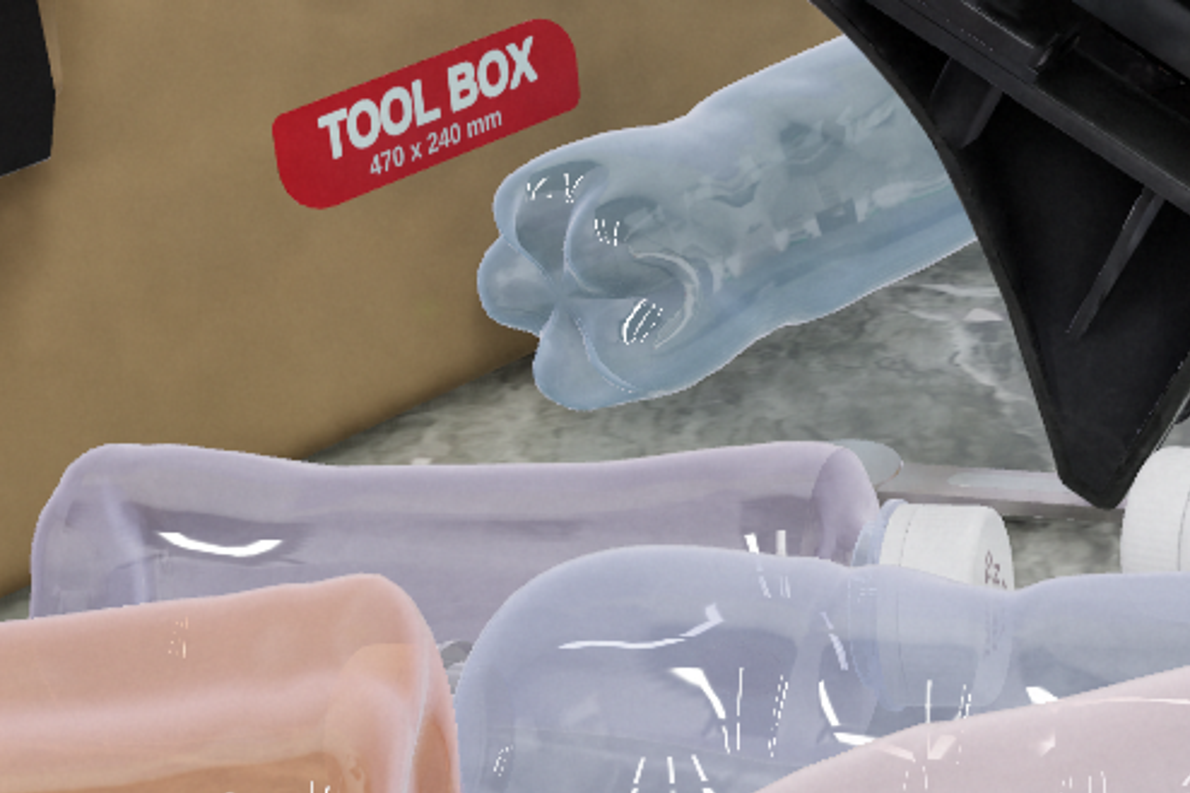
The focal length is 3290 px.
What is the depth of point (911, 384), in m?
0.723
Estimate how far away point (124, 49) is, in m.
0.650
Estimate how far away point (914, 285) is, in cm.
77.6
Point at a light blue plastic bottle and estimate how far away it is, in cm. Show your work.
Location: (868, 208)
Endpoints: (658, 125), (764, 337)
Apparent size = sqrt((764 - 658)**2 + (337 - 125)**2) = 237 px
Actual size ~ 5.2 cm
Depth = focal length * actual size / apparent size = 3290 * 5.2 / 237 = 72.2 cm
